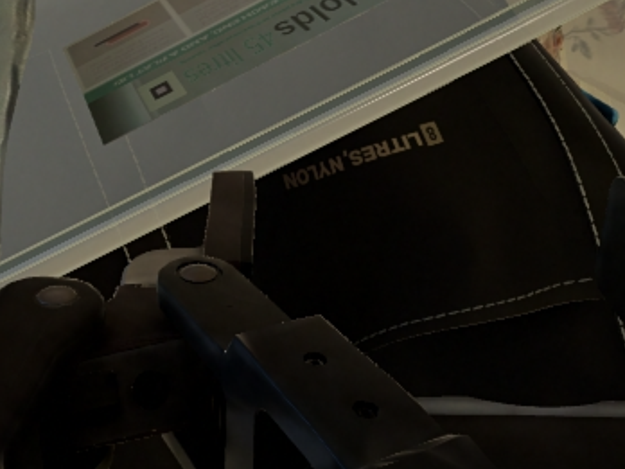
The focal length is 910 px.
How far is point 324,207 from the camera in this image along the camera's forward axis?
0.470 m

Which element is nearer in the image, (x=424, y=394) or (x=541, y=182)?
(x=541, y=182)

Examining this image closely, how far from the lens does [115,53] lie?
37.6 centimetres

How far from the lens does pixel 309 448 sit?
8.7 cm

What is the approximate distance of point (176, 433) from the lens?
4.84 inches

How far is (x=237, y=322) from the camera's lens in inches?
4.26

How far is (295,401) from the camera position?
8.9cm

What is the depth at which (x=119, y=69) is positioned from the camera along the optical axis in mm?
365

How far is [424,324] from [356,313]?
1.42 inches

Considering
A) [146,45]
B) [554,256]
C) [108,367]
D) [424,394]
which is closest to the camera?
[108,367]

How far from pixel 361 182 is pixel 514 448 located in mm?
368

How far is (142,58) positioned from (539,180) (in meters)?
0.209

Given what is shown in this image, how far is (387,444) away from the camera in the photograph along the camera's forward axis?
0.277 ft

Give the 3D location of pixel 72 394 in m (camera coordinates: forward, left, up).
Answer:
(0.112, 0.030, -0.020)

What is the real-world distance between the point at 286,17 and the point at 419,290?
153mm

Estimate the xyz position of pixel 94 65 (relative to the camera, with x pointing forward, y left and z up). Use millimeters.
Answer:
(374, 91, 71)

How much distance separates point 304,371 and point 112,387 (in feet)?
0.108

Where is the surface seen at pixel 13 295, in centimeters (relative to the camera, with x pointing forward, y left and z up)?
(11.2, 3.8, -0.8)

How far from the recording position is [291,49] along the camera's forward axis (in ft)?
1.079

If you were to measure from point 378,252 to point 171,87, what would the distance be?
15.5 cm

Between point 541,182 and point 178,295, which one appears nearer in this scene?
point 178,295

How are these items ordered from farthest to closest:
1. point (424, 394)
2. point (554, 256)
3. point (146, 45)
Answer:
point (424, 394) > point (554, 256) > point (146, 45)

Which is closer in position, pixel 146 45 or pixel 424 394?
pixel 146 45
